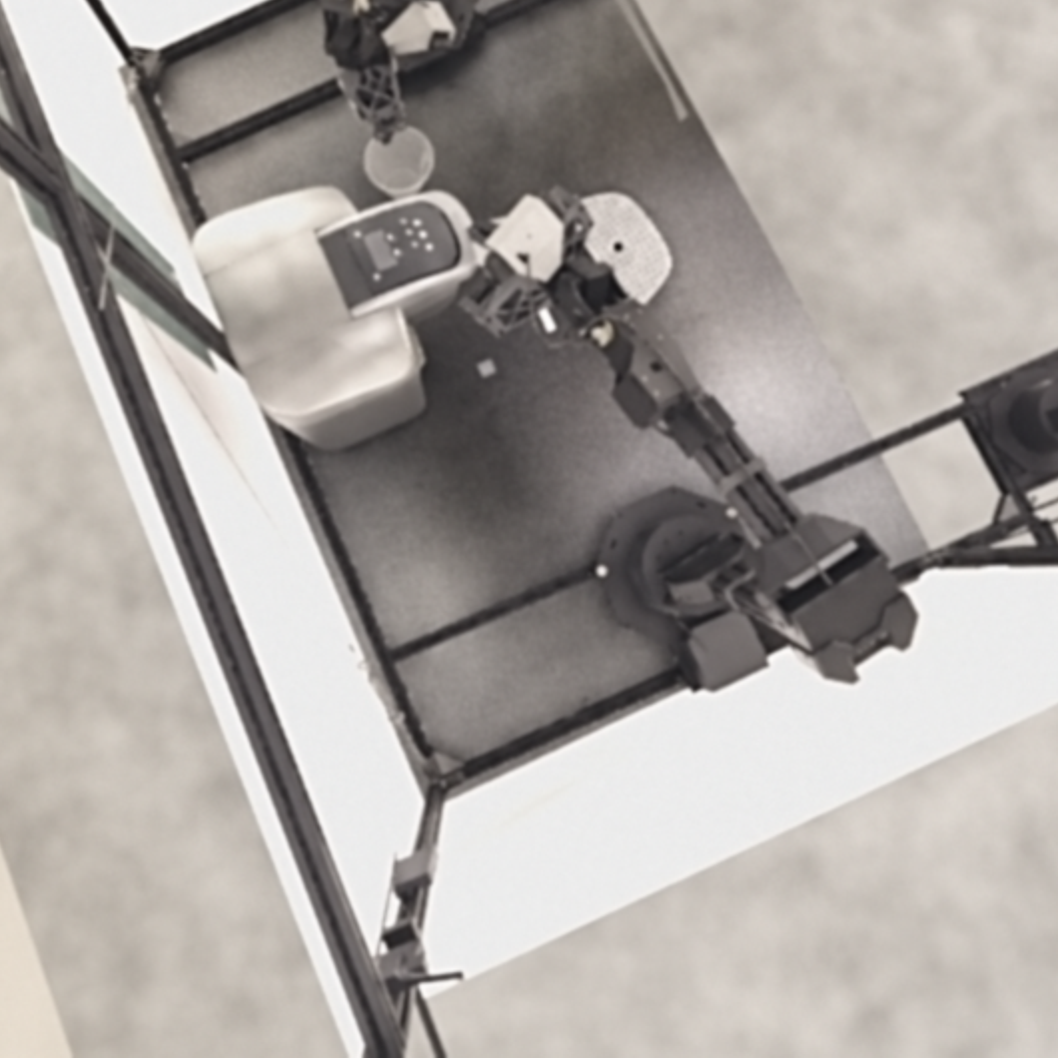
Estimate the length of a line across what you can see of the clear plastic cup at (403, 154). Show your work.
Physical size ≈ 9.7 cm
Endpoints: (379, 186), (419, 133)
Apparent size = √((419 - 379)² + (186 - 133)²) = 66 px
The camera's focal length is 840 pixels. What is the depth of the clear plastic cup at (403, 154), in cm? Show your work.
Depth = focal length × physical size / apparent size = 840 × 9.7 / 66 = 123.5 cm
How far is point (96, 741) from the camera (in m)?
1.926
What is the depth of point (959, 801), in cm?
178.7
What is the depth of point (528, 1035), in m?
1.790
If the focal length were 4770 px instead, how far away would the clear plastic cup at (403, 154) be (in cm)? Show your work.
Depth = focal length × physical size / apparent size = 4770 × 9.7 / 66 = 701.0 cm
